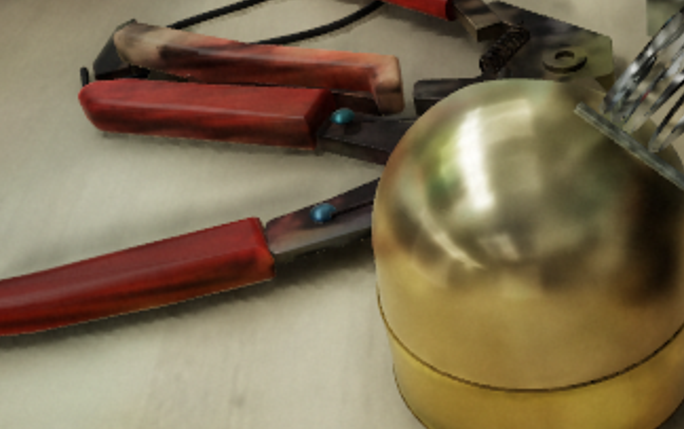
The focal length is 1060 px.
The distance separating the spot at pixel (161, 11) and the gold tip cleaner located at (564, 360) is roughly 263 mm.
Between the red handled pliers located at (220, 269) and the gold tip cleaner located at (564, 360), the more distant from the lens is the red handled pliers.
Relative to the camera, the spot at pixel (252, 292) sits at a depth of 267 mm.
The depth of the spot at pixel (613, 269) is 183 mm.
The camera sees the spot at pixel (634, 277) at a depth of 185 mm.
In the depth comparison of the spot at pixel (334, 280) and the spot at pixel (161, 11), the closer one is the spot at pixel (334, 280).
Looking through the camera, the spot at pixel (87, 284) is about 263 mm away.
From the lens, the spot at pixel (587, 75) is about 301 mm away.
